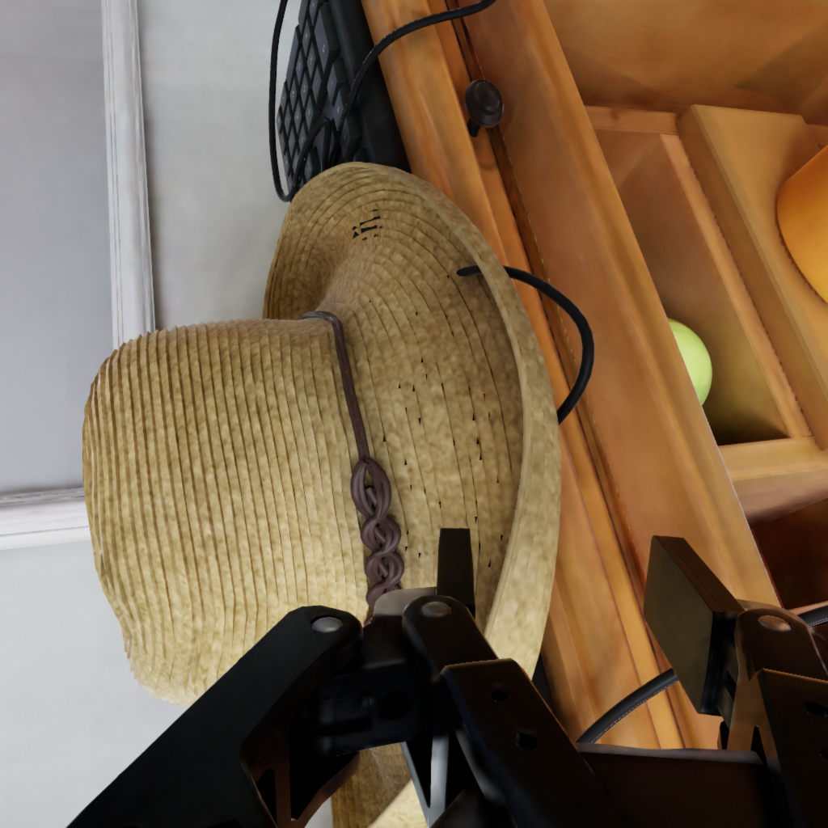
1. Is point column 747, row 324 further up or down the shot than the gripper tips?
up
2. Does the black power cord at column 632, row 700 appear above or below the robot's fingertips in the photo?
below
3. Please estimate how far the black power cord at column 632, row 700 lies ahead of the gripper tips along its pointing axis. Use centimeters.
1.4 centimeters
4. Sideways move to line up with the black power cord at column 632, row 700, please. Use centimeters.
right 2.6 centimeters
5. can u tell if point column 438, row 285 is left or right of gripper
left
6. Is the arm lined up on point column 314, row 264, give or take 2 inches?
no
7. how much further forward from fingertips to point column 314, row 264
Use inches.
8.9 inches
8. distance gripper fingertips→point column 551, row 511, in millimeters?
33 millimeters
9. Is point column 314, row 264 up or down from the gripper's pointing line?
up
